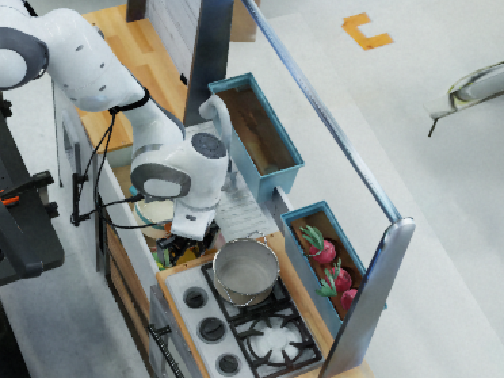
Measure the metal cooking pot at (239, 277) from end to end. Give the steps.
True size ≈ 13.1 cm
Edge pixels: (215, 286), (276, 256)
Size in pixels = √((276 − 215)² + (286 − 256)²) = 68 px
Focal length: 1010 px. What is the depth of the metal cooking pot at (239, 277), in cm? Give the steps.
Distance from the camera = focal length × true size / size in pixels = 1010 × 13.1 / 68 = 194.6 cm
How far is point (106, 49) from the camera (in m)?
1.695
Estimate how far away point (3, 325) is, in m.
2.442
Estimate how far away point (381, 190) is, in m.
1.591
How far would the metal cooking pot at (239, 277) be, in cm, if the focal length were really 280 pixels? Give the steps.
Distance from the camera = focal length × true size / size in pixels = 280 × 13.1 / 68 = 53.9 cm
